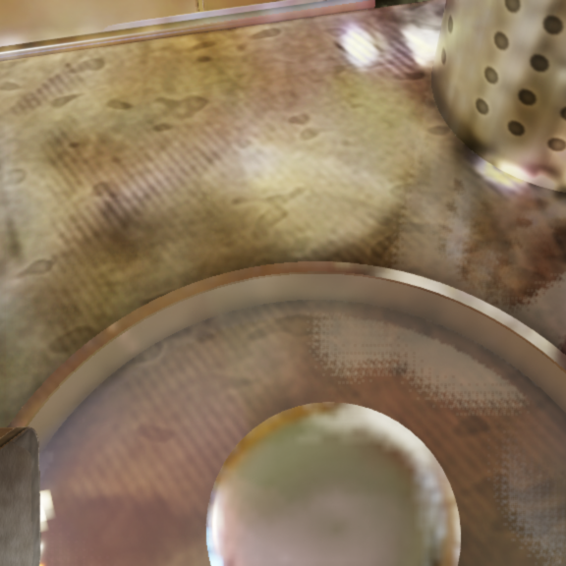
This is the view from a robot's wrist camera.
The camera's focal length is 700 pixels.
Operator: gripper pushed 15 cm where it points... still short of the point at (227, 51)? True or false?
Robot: true
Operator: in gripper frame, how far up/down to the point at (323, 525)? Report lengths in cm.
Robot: down 1.5 cm
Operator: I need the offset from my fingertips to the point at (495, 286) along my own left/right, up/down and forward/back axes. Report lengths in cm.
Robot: right 6.1 cm, up 1.9 cm, forward 12.1 cm
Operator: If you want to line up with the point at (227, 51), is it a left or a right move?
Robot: left
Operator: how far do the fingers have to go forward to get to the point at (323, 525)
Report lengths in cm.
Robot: 1.5 cm
